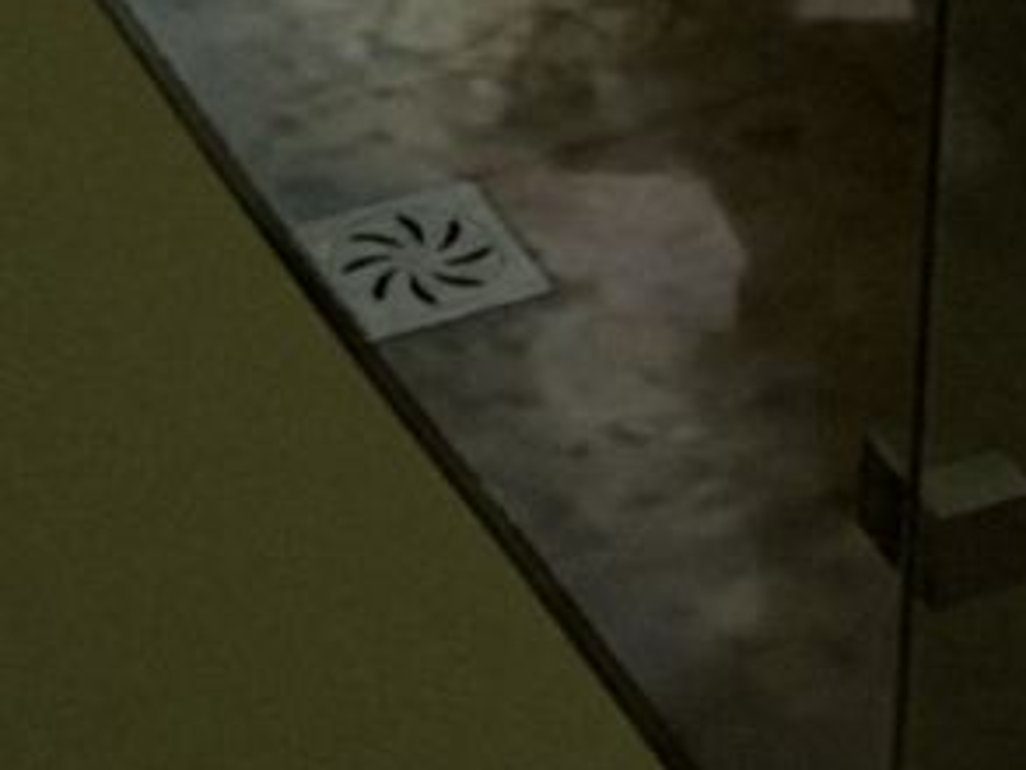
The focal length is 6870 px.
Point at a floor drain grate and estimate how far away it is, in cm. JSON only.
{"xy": [411, 281], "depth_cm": 322.9}
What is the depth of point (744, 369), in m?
3.18
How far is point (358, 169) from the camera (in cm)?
330.1
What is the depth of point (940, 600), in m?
2.69
